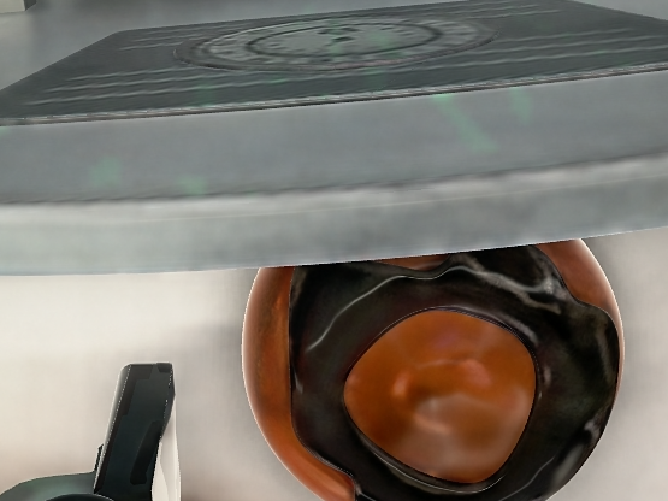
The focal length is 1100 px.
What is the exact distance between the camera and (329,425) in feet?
0.538

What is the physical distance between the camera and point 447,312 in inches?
6.36

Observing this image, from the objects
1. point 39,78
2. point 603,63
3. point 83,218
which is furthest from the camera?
point 39,78

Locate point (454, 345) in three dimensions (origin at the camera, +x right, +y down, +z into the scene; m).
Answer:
(0.018, 0.014, 0.166)

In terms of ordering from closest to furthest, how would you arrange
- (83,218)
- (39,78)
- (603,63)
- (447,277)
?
(83,218) < (447,277) < (603,63) < (39,78)

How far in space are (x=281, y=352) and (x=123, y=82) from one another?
0.061 metres

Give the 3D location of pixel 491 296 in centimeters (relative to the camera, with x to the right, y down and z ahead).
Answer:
(2.3, 0.7, 15.9)

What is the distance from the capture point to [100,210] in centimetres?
12.7

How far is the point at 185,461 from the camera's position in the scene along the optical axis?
19.5cm

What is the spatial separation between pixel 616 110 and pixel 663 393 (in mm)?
66

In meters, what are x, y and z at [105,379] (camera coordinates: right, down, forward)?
(-0.039, 0.022, 0.188)

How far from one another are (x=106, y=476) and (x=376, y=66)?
3.66 inches

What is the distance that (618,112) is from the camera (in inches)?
5.89

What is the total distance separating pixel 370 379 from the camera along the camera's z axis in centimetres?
16.5

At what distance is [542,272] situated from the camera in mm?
160

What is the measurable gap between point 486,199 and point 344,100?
1.92 inches

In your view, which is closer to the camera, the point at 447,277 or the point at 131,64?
the point at 447,277

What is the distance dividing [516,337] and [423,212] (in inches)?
1.75

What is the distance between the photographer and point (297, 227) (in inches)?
4.94

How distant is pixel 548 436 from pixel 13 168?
87 millimetres

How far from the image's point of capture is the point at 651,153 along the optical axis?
5.11 inches

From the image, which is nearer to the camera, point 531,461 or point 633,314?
point 531,461

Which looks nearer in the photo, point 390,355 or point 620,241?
point 390,355
